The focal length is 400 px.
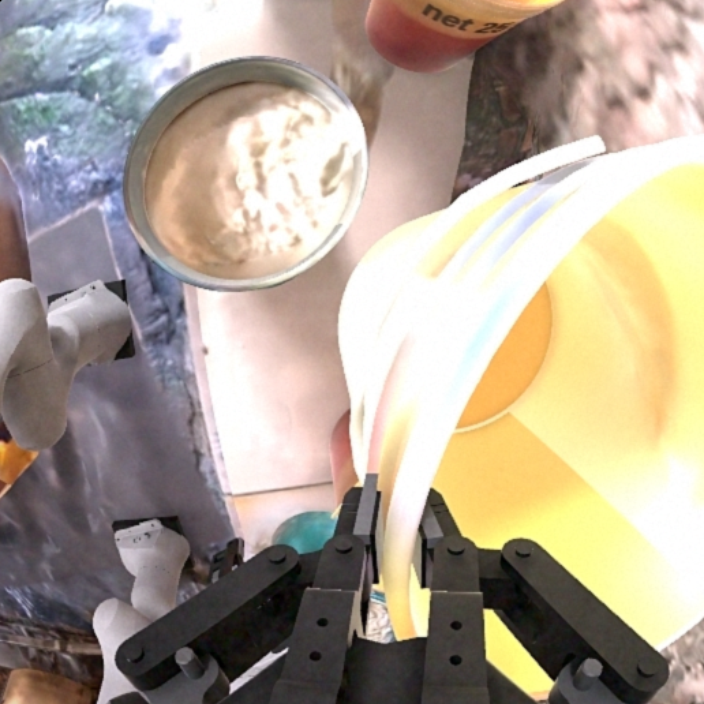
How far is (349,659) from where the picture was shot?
66 millimetres

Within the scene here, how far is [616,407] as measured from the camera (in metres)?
0.36

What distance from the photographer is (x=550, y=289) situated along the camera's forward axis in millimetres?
477

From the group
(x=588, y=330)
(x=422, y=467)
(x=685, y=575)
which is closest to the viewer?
(x=422, y=467)

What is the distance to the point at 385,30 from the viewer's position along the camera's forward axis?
0.64 m

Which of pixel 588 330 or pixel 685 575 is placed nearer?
pixel 685 575

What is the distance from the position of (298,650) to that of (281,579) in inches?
1.11

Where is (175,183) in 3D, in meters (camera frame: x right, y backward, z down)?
(-0.243, -0.479, -0.231)

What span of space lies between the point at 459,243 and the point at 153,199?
1.584 ft

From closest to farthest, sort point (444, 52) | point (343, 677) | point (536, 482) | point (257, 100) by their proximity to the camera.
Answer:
point (343, 677) < point (536, 482) < point (257, 100) < point (444, 52)

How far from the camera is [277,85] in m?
0.47

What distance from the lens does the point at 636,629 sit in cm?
18.4

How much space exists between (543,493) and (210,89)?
656mm

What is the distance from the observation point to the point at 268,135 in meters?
0.47

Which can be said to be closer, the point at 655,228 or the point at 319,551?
the point at 319,551

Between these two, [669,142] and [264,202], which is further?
[264,202]

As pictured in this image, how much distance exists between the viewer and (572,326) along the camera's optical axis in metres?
0.45

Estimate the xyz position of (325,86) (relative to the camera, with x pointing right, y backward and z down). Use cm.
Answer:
(-4.6, -43.6, -33.9)

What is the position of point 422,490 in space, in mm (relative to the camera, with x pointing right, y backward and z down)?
(18, -97, 35)

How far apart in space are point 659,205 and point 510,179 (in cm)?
15.5

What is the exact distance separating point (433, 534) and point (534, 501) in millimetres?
315

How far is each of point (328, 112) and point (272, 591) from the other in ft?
1.85

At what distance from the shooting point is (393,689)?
0.189 feet
